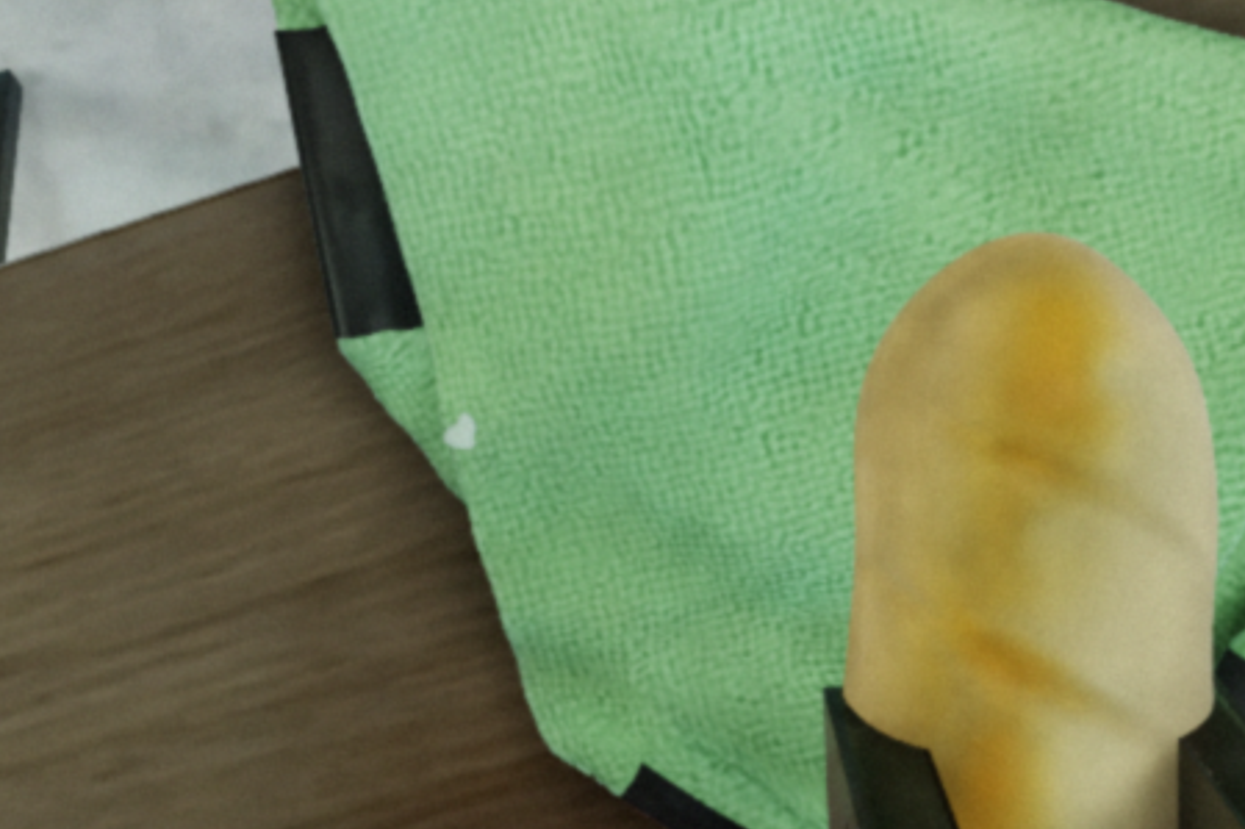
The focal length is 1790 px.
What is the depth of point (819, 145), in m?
0.268
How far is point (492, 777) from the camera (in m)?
0.311
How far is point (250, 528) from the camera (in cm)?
29.9
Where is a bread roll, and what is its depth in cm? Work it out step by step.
Pixel: (1055, 364)
Endpoints: (851, 597), (1214, 605)
Apparent size = sqrt((1214 - 851)**2 + (605 - 597)**2) = 363 px
Actual size ~ 3.0 cm
Distance = focal length * actual size / apparent size = 1790 * 3.0 / 363 = 14.8 cm
